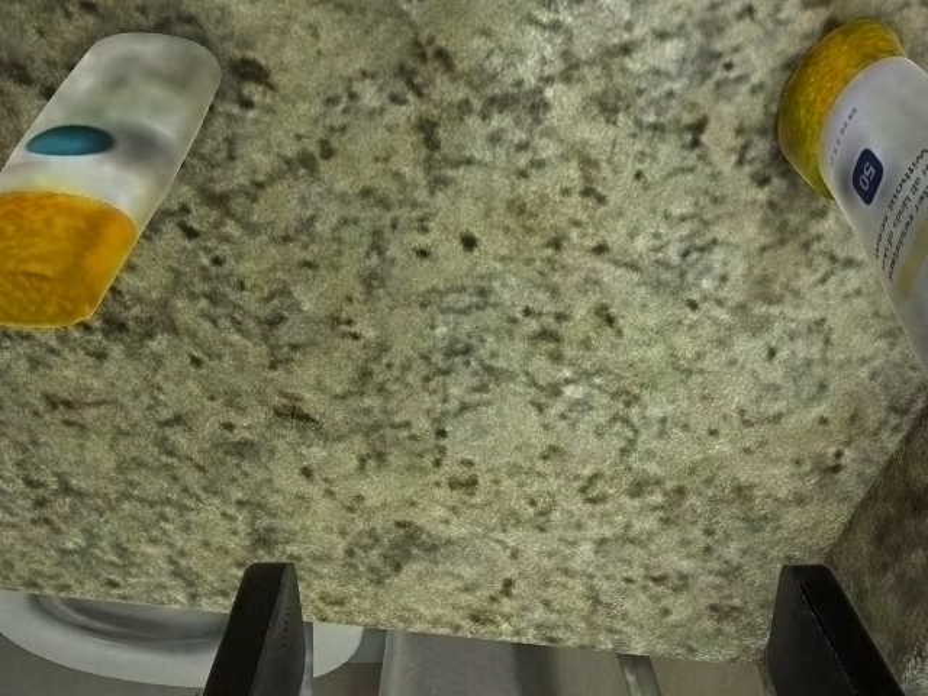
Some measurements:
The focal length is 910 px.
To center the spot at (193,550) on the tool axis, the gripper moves 14.3 cm left and 17.3 cm down.
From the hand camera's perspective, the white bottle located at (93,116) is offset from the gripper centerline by 5.6 cm up.
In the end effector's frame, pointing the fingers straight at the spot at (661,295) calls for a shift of 6.2 cm right and 2.2 cm down.
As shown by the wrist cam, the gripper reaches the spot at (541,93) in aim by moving up.
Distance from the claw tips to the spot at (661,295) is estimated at 20.3 cm.
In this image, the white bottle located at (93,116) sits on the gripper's left.
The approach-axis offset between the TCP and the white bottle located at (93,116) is 11.6 cm.
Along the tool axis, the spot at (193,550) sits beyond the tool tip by 23.9 cm.
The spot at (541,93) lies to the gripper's right.
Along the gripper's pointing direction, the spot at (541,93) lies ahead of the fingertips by 17.1 cm.
